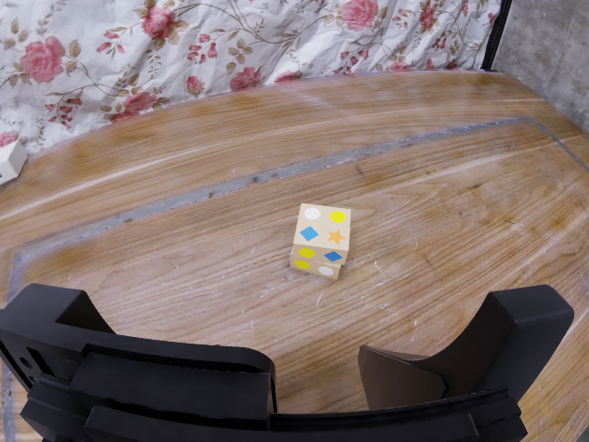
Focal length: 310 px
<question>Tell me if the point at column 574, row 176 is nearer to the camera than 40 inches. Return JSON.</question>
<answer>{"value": true}</answer>
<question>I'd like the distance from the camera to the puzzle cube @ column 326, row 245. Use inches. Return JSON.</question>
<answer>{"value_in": 10.6}</answer>
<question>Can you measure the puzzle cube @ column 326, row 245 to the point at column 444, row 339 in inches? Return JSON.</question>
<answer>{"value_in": 5.9}</answer>
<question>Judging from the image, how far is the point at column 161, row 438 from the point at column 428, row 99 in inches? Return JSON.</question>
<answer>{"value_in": 26.4}</answer>
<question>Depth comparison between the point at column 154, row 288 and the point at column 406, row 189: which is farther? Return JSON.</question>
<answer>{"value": "point at column 406, row 189"}</answer>
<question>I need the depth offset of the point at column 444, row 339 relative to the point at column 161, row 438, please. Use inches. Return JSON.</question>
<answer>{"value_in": 9.2}</answer>
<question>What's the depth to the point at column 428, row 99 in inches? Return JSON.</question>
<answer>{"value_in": 22.3}</answer>
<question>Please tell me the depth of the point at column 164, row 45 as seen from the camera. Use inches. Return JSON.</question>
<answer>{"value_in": 16.7}</answer>
